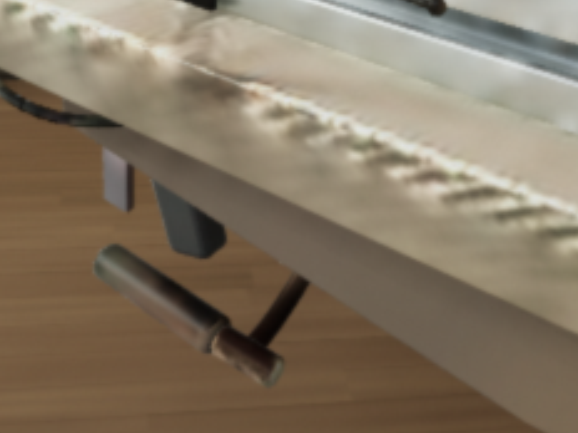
Question: Where along the depth axis is the spot at <295, 80>, counting from the camera? A rough figure will do.
Answer: 0.21 metres.

Question: Where along the depth axis is the spot at <143, 230>, counting from the camera? A rough figure will do.
Answer: 1.31 metres.

Question: Where along the depth axis is the spot at <270, 262>, counting from the camera? A rough figure will do.
Answer: 1.28 metres.

Question: Where along the depth axis is the spot at <489, 431>, counting from the camera? A rough figure will do.
Answer: 1.06 metres.

Question: Where along the depth axis is the spot at <66, 270>, counting from the camera? A rough figure will do.
Answer: 1.22 metres.

